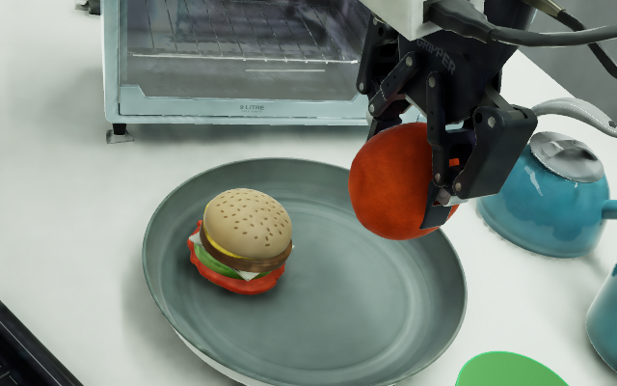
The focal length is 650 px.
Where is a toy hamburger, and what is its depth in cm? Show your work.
Pixel: (238, 234)
Edges: (219, 285), (269, 195)
Apparent size = sqrt((269 - 219)^2 + (285 - 195)^2) = 103 px
Actual size: about 7.8 cm
Distance from the camera = focal length * actual size / apparent size = 650 * 7.8 / 103 = 49.2 cm
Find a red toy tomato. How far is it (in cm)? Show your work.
Pixel: (395, 163)
Edges: (385, 129), (397, 240)
Apparent size = sqrt((397 - 385)^2 + (240 - 129)^2) = 112 px
Actual size: about 7.4 cm
Distance from the camera = focal length * actual size / apparent size = 650 * 7.4 / 112 = 42.9 cm
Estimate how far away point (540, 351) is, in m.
0.52
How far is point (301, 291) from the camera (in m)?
0.51
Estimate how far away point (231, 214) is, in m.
0.48
